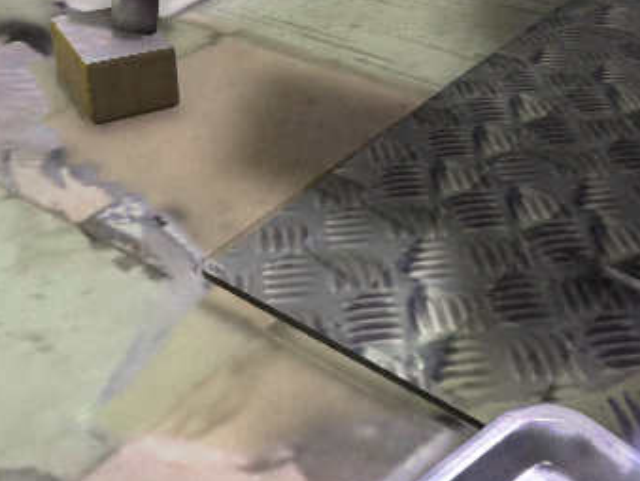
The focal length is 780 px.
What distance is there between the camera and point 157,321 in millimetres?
448

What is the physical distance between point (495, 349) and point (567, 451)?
74 millimetres

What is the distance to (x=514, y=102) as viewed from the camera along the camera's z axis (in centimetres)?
63.6

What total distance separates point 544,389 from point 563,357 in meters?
0.03

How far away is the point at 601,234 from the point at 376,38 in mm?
354

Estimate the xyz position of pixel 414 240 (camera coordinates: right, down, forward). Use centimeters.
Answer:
(6.1, -0.1, 50.1)

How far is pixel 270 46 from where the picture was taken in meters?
0.75

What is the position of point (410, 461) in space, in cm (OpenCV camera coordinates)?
(4.2, 10.2, 37.3)

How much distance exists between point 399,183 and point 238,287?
0.15 meters

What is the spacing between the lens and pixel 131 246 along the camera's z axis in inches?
19.78

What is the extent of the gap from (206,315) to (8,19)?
1.702 ft

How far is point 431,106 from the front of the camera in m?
0.63

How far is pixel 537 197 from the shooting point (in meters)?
0.53

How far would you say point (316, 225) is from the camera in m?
0.52

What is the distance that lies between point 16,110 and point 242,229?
0.26 meters

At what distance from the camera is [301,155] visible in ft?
1.93

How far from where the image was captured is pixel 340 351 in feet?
1.43

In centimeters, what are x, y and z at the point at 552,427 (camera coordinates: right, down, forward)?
(10.8, 8.6, 36.8)
